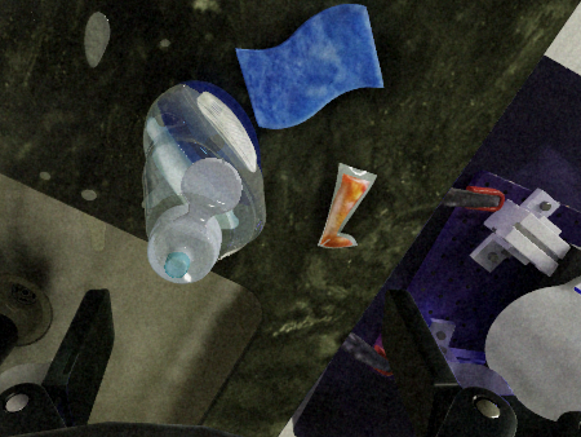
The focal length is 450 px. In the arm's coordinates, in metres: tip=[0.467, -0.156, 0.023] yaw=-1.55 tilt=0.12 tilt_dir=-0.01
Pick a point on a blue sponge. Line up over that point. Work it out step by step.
Blue sponge: pixel (280, 88)
Where the gripper would land: (244, 216)
Gap right in the image ≈ 0.033 m
Gap up in the image ≈ 0.043 m
Image right, in the arm's axes = (cos(yaw), sin(yaw)) = (cos(-1.55), sin(-1.55)) = (0.021, -1.000)
Image up, in the arm's axes = (-sin(yaw), cos(yaw)) = (1.000, 0.021)
Move = gap right × image right + gap up × image up = 0.033 × (0.021, -1.000) + 0.043 × (1.000, 0.021) = (0.044, -0.032) m
Goal = tip + move = (0.467, -0.156) + (0.044, -0.032) = (0.511, -0.188) m
Length of the move = √(0.044² + (-0.032)²) = 0.054 m
Lined up before moving (within 0.02 m)? 0.054 ≥ 0.02, so no
